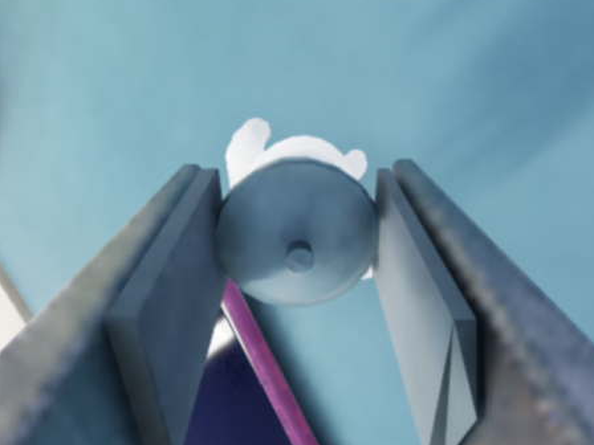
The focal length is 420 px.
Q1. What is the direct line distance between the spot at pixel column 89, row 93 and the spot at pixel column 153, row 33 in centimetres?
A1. Straight line: 4.6cm.

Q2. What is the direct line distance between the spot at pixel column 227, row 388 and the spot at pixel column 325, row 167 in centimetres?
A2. Straight line: 14.0cm.

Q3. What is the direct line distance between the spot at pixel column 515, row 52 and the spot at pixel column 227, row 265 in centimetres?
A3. Straight line: 9.9cm.

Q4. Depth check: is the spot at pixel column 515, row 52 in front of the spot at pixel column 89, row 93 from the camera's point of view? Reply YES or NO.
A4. YES.

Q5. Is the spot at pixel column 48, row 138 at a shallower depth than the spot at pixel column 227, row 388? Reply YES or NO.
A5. NO.

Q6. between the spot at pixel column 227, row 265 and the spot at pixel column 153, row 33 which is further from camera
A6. The spot at pixel column 153, row 33 is deeper.

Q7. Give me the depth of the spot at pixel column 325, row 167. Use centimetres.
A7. Somewhere near 6.7cm.

